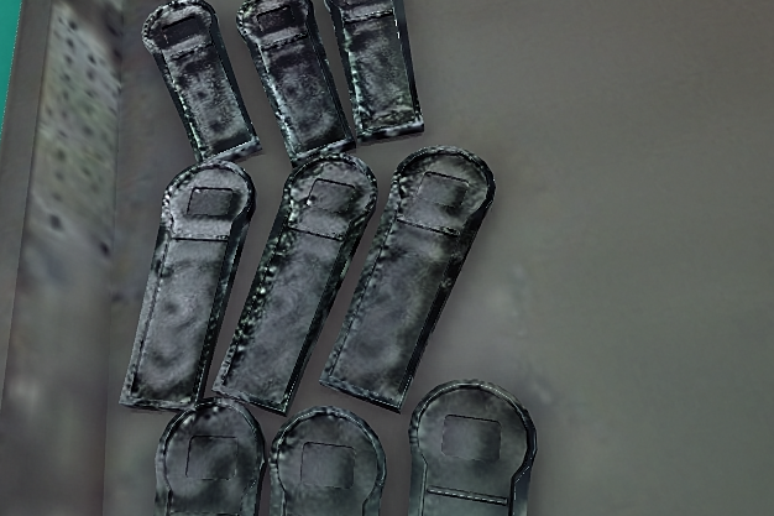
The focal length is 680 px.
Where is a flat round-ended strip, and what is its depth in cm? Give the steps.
Location: (385, 46)
Opposite edges: (340, 56), (409, 43)
Span in the image = √((409 − 340)² + (56 − 43)²) = 70 px
Actual span ≈ 1.6 cm
Depth = focal length × actual span ÷ span in the image = 680 × 1.6 ÷ 70 = 15.5 cm
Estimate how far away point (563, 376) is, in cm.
11.9
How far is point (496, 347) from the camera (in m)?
0.12
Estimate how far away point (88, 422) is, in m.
0.12
